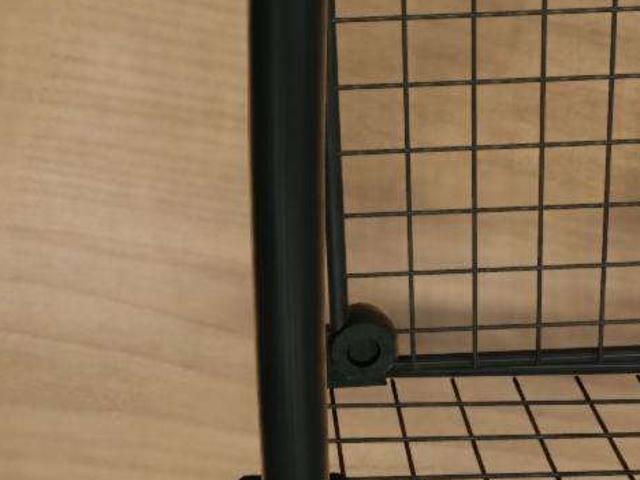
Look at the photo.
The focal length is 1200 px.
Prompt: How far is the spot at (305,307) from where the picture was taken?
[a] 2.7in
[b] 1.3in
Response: a

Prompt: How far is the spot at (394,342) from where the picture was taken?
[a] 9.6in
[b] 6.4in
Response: a

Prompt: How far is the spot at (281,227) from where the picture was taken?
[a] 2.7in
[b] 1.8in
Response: a

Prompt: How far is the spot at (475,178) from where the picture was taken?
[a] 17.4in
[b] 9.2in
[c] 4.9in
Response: b

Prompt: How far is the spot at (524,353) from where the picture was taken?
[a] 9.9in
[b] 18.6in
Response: a

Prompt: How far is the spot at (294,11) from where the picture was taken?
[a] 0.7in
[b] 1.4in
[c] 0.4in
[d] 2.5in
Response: d

